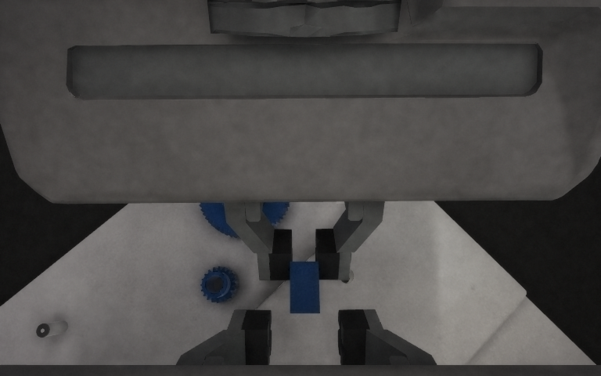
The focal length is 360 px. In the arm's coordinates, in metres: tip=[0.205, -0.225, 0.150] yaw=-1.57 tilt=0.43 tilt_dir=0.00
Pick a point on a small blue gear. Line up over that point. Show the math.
Small blue gear: at (205, 287)
Where the gripper would land: (303, 311)
Error right in the picture ≈ -0.058 m
Error up in the picture ≈ 0.014 m
Picture right, in the arm's axes = (cos(yaw), sin(yaw)) = (cos(-1.57), sin(-1.57)) = (0.001, -1.000)
Picture up, in the arm's axes = (-sin(yaw), cos(yaw)) = (1.000, 0.001)
Move = error right × picture right + error up × picture up = -0.058 × (0.001, -1.000) + 0.014 × (1.000, 0.001) = (0.014, 0.058) m
New position = tip + move = (0.205, -0.225) + (0.014, 0.058) = (0.219, -0.167) m
Length of the move = √(0.014² + 0.058²) = 0.060 m
Lined up already (within 0.02 m)? 0.060 ≥ 0.02, so no
